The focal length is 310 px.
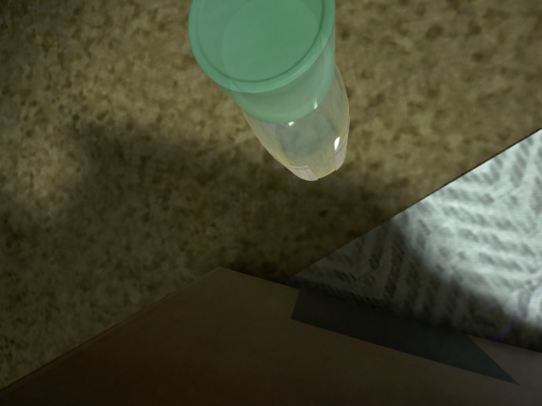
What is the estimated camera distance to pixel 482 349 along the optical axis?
0.115m

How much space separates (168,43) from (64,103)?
7.4cm

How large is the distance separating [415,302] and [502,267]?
38 millimetres

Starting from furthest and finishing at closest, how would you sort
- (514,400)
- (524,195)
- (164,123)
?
(164,123)
(524,195)
(514,400)

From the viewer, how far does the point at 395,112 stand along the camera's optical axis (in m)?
0.144

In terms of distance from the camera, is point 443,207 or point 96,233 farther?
point 96,233

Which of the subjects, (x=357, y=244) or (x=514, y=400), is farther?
(x=357, y=244)

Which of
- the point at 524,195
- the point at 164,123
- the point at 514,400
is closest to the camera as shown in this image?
the point at 514,400

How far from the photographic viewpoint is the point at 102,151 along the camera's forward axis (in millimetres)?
177

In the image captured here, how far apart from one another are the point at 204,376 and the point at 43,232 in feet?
0.567

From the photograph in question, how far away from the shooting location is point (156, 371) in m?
0.063

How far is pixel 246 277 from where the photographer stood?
0.461ft

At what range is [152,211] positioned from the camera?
170 mm

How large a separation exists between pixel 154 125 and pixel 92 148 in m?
0.041

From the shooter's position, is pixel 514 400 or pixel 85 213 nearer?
pixel 514 400

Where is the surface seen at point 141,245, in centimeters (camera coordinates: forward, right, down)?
(17.1, -7.2, 2.4)

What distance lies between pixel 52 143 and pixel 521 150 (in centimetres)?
24.3

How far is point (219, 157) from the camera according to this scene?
16.2 cm

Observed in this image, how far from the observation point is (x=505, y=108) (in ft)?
0.440

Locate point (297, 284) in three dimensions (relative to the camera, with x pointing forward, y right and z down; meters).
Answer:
(0.149, 0.013, 0.040)

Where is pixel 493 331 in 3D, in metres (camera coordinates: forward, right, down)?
(0.131, 0.095, 0.055)

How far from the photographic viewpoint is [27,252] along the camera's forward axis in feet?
0.614

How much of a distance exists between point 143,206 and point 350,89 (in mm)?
125
